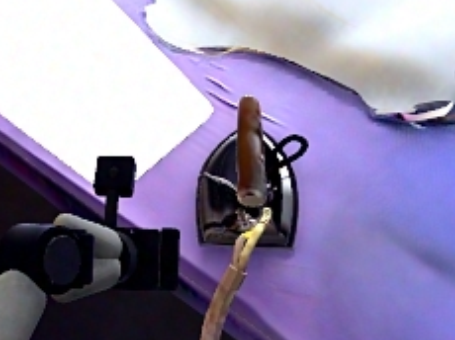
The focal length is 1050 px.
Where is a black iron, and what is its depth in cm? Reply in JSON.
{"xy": [246, 184], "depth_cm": 136.6}
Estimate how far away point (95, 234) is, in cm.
105.4
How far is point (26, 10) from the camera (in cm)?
174.6
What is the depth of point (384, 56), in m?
1.558
